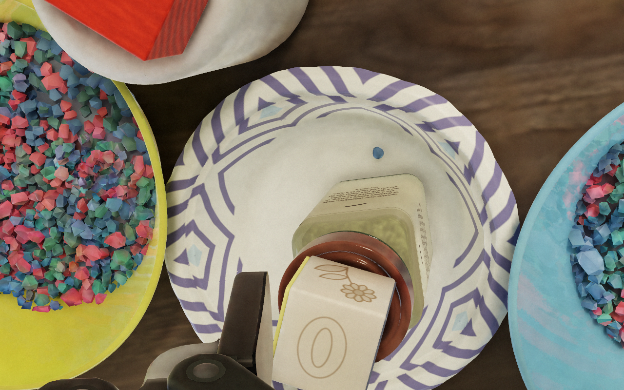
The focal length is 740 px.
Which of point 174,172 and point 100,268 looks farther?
point 100,268

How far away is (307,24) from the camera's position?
0.328 metres

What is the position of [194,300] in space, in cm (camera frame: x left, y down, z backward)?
(5.2, 4.6, -32.8)

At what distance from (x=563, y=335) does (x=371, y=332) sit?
131mm

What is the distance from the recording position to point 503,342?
0.345 metres

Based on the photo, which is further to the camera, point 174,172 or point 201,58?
point 174,172

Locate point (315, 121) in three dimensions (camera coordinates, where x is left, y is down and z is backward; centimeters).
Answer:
(-0.1, -3.3, -33.1)

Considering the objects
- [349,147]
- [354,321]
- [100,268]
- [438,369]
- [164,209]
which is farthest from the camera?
[100,268]

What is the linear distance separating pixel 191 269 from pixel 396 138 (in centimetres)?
10.7

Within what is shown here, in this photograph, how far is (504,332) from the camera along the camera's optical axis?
1.128 feet

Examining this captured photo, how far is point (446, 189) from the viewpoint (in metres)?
0.329

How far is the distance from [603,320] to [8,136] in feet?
0.901

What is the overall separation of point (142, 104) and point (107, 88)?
0.131ft

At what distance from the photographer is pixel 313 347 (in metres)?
0.211

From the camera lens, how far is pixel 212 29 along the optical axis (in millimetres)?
233

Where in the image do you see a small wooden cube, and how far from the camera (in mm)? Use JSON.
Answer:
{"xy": [329, 348], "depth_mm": 210}

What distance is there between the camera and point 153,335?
382 millimetres

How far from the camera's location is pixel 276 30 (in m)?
0.295
